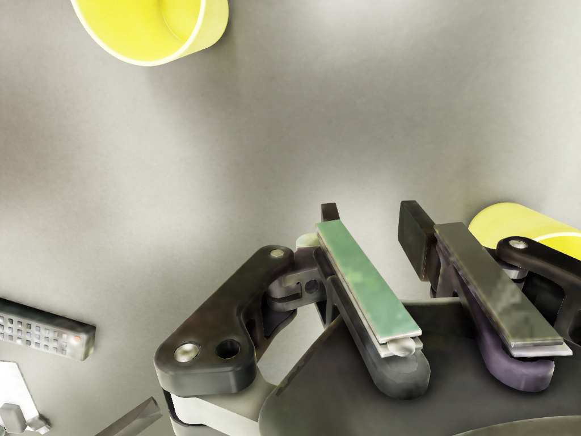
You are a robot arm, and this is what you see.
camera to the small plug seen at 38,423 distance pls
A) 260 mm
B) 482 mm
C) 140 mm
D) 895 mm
B
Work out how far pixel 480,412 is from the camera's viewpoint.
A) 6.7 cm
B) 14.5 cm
A
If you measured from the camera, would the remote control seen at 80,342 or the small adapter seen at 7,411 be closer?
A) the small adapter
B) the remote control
B
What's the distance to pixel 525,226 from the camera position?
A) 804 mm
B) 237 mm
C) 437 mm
B
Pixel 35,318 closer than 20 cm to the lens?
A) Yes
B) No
B
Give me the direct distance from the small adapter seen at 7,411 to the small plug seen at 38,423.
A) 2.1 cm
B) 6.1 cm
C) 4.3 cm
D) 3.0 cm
C
